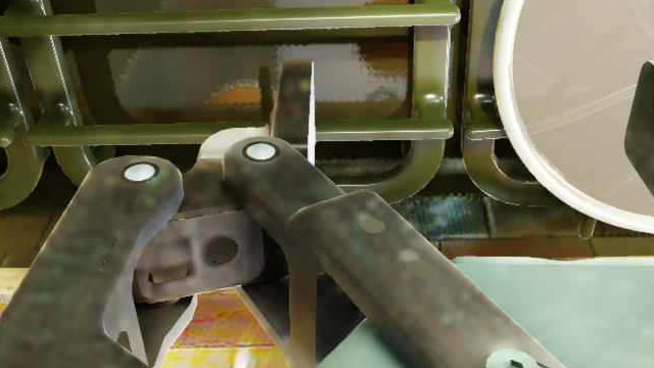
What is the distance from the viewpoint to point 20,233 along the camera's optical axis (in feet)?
1.525

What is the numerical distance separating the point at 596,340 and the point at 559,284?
0.41 inches

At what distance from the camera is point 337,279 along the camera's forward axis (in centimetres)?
9.4

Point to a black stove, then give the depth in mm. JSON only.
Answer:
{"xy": [77, 164], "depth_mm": 394}

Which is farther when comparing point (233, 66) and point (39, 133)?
point (233, 66)

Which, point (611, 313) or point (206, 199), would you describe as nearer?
point (611, 313)

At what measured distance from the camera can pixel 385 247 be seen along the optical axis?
0.092 m

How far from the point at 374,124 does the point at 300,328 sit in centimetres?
24.7

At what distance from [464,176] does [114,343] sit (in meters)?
0.357

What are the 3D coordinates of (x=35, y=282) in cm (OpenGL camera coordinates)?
(-3.5, -1.2, -9.3)

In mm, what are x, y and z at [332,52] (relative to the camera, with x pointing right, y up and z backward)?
(3, 66, -386)

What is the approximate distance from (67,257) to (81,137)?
27.1 centimetres

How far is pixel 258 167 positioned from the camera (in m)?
0.116

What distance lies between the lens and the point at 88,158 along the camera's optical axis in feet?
1.291

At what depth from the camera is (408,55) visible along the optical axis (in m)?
0.385

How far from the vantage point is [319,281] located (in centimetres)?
9.9

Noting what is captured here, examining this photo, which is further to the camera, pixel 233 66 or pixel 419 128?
pixel 233 66

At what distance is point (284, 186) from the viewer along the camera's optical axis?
111 mm
